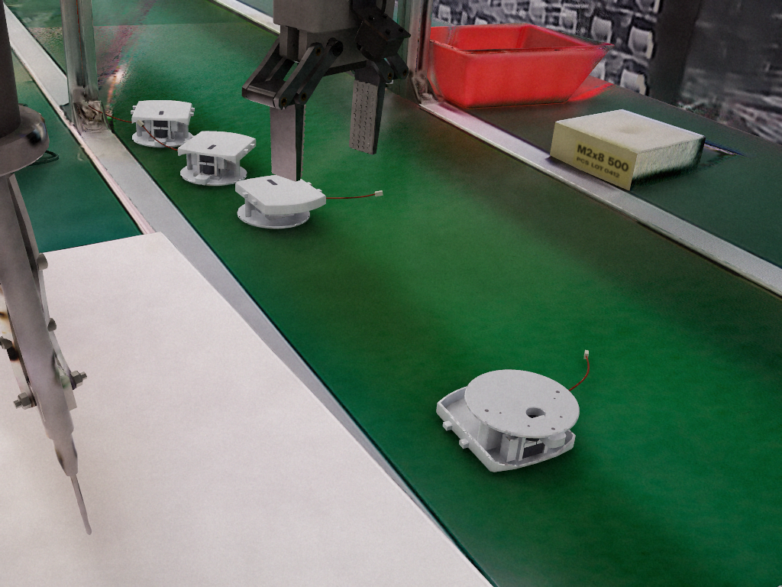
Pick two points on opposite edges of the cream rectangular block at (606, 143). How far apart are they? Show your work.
True span ~ 17.1 cm
Edges: (554, 126), (695, 172)
Apparent span = sqrt((695 - 554)**2 + (172 - 126)**2) = 148 px
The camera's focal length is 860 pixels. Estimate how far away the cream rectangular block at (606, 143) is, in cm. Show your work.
Distance = focal length * true span / apparent span = 860 * 17.1 / 148 = 99.4 cm
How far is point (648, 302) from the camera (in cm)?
68.4
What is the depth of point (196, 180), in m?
0.830
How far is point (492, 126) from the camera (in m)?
1.096
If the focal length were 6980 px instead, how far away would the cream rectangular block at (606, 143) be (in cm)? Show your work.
Distance = focal length * true span / apparent span = 6980 * 17.1 / 148 = 806.5 cm
